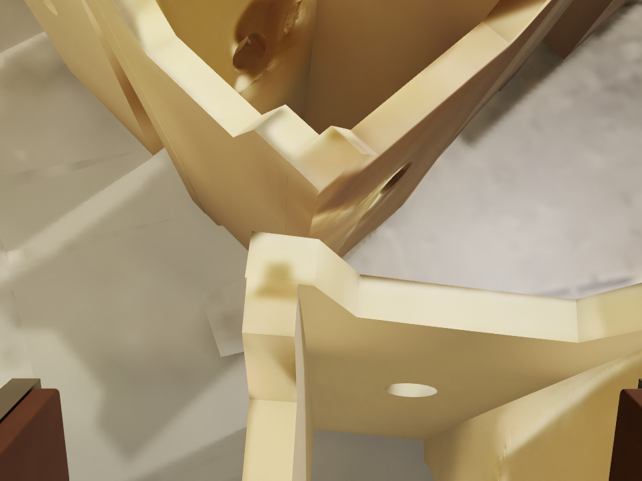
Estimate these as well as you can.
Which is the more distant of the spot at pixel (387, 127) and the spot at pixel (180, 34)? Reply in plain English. Looks like the spot at pixel (180, 34).
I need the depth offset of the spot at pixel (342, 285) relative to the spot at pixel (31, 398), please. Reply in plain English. It's 4.7 centimeters farther away.
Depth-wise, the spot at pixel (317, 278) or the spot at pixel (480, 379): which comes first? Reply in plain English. The spot at pixel (317, 278) is the nearer one.
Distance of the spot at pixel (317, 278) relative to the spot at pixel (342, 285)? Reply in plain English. About 1.0 centimeters apart.
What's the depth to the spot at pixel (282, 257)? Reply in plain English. 11.6 centimeters from the camera.
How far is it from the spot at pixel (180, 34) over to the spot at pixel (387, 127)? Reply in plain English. I'd say 8.1 centimeters.
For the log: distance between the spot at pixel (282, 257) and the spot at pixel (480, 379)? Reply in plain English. Best guess: 7.5 centimeters.
